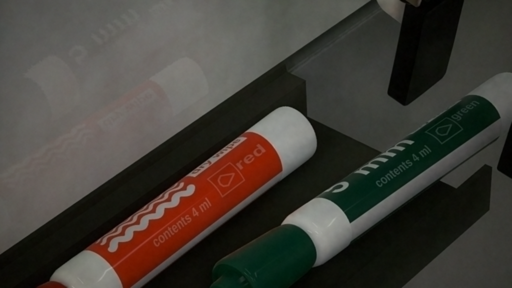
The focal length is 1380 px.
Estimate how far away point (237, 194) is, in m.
0.391
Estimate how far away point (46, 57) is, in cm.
35.4
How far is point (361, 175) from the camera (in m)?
0.384
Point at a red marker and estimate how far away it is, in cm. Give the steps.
Position in the image: (102, 266)
Opposite edges: (169, 188), (205, 237)
Size in pixels = sqrt((205 - 169)^2 + (237 - 188)^2) = 61 px
Physical size ≈ 1.7 cm
Distance = focal length * physical size / size in pixels = 1380 * 1.7 / 61 = 38.5 cm
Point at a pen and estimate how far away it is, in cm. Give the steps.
Position in the image: (350, 205)
Opposite edges: (393, 145), (424, 190)
Size in pixels = sqrt((424 - 393)^2 + (190 - 145)^2) = 55 px
Physical size ≈ 1.6 cm
Distance = focal length * physical size / size in pixels = 1380 * 1.6 / 55 = 40.1 cm
